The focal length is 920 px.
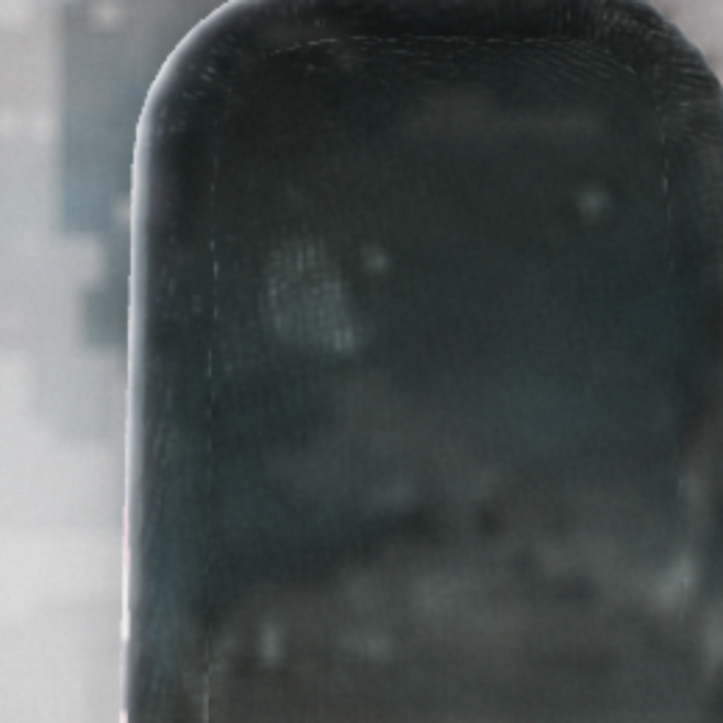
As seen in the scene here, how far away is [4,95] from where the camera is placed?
12.5 cm

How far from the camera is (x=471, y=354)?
0.09 meters

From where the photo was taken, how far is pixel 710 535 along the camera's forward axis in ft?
0.27

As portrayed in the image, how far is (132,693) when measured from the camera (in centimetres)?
8.8

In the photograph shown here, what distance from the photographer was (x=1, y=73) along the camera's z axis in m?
0.12

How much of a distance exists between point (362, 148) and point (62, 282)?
2.16 inches

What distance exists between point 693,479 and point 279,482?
3.8 cm

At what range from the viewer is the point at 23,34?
0.12 m

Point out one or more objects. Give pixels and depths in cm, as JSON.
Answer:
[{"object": "black glasses case", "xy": [529, 482], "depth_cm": 8.4}]

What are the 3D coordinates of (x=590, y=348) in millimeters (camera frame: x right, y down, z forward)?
(21, -1, 84)

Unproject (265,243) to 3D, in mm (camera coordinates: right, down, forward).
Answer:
(-9, -11, 86)

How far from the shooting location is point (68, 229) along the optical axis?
123 mm

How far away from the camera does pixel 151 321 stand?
0.288ft
